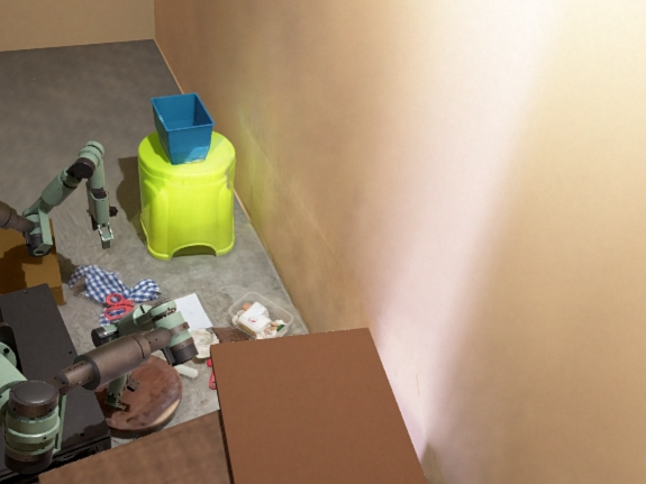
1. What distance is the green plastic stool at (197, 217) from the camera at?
267 cm
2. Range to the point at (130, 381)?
213 cm
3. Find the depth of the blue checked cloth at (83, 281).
259 cm
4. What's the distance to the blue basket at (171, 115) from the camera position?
265 cm
